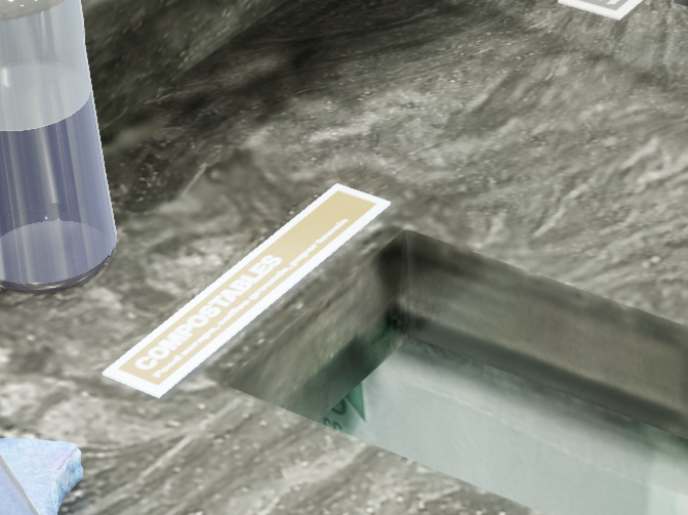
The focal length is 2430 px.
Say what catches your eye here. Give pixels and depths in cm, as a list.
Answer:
- clear container [32,43]: 108.1 cm

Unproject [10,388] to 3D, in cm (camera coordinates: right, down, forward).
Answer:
(-15.0, 5.9, 109.8)

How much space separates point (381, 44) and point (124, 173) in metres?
0.179

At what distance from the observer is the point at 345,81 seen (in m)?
1.305

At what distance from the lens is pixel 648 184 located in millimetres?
1206

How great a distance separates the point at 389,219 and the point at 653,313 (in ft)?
0.490

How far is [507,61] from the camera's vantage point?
1.312 metres

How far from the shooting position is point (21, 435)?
1069 mm

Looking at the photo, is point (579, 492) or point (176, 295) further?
point (579, 492)

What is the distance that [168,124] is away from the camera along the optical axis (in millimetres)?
1278

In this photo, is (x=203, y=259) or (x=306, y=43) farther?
(x=306, y=43)

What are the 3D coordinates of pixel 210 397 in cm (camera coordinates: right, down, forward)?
(-5.9, 6.2, 108.4)

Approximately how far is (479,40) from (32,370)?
1.165 feet

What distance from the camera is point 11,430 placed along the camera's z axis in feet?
3.520

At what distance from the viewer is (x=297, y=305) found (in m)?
1.138

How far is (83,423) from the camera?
3.524 ft

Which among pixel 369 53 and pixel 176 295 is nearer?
pixel 176 295

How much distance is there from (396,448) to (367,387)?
0.122 ft
